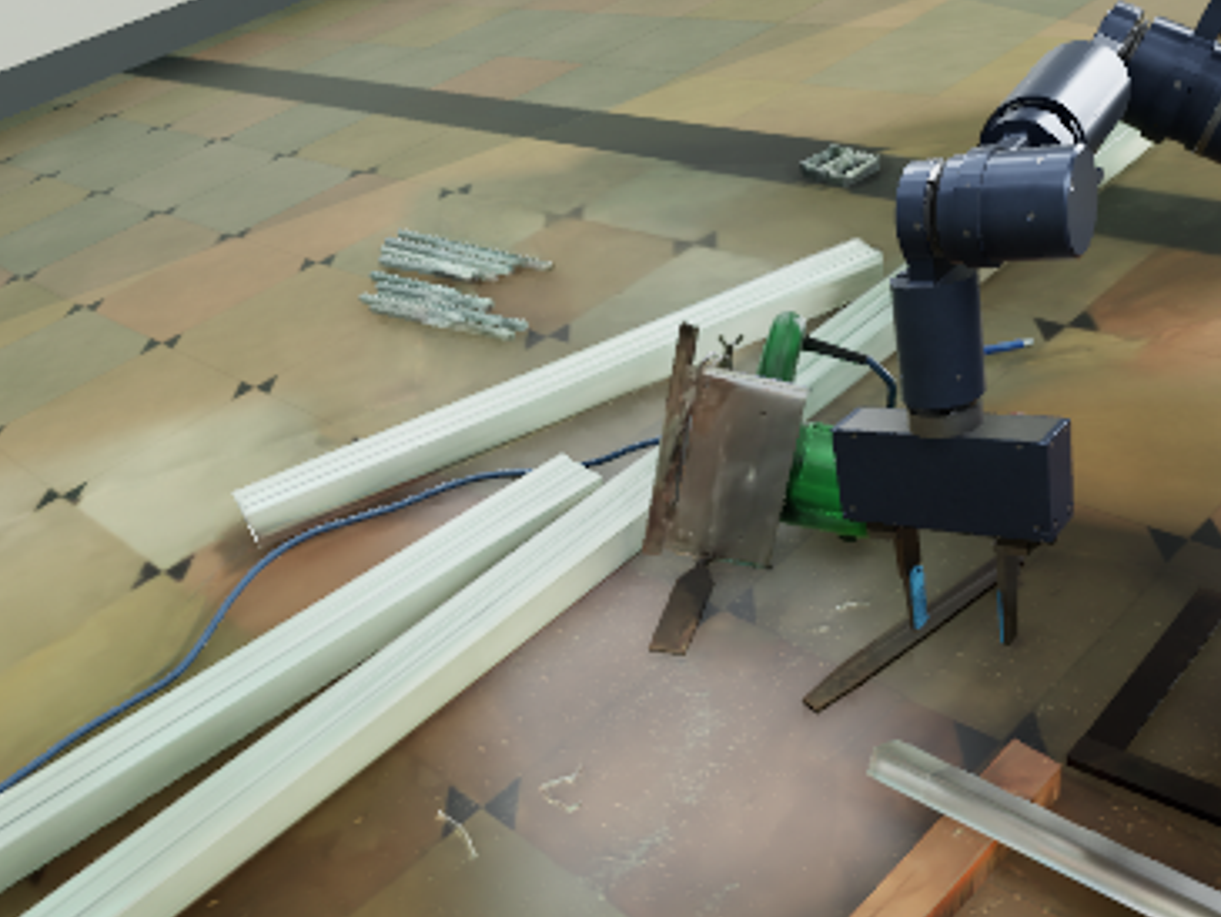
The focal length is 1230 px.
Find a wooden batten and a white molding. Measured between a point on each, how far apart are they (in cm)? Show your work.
Wooden batten: at (934, 868), depth: about 86.2 cm
White molding: at (282, 500), depth: about 140.8 cm
Offset across the image: about 68.8 cm
Depth offset = 140.8 - 86.2 = 54.6 cm
Straight-line distance = sqrt(offset across the image^2 + depth offset^2) = sqrt(68.8^2 + 54.6^2) = 87.8 cm
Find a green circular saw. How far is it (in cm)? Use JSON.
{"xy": [761, 460], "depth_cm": 114.5}
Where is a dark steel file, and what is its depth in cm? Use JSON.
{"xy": [831, 691], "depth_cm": 105.7}
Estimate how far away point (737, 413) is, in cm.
112.7
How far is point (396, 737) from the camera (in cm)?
111.8
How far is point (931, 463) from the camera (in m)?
0.860
